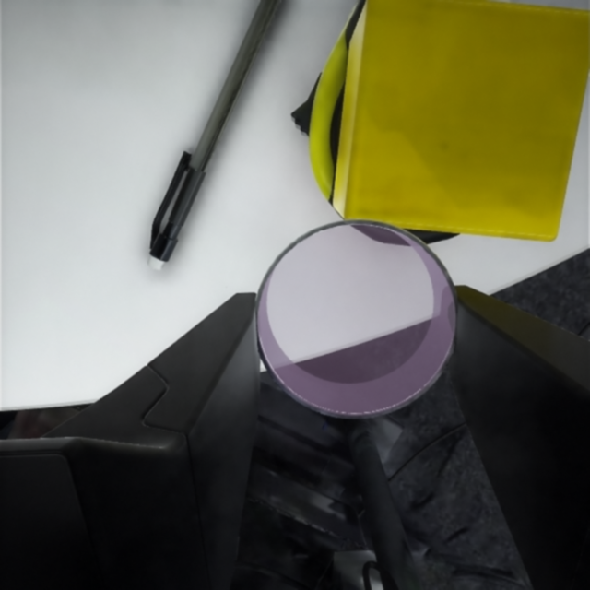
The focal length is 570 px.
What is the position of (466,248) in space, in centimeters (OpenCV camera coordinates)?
(7.1, -1.9, 23.7)

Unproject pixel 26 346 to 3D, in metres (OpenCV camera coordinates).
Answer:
(-0.115, 0.022, 0.245)

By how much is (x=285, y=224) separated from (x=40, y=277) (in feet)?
0.344

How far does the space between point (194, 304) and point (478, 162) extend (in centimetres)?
14.5

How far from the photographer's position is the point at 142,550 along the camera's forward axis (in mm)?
47

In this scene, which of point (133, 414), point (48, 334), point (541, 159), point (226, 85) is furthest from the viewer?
point (48, 334)

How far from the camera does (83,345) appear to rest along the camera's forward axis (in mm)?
245

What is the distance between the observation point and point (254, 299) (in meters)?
0.102

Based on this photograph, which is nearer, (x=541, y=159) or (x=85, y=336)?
(x=541, y=159)

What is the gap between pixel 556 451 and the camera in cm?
7.1

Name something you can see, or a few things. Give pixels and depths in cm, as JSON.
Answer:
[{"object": "pen", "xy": [201, 163], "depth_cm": 22.2}]

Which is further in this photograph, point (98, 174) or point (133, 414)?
point (98, 174)

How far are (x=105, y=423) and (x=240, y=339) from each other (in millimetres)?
27

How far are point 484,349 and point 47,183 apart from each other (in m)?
0.199

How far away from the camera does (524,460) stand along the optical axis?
0.079m

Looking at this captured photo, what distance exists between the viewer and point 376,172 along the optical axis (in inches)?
5.05

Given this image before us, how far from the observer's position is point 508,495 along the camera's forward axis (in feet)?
0.278

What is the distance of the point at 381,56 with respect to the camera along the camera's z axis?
12.3cm
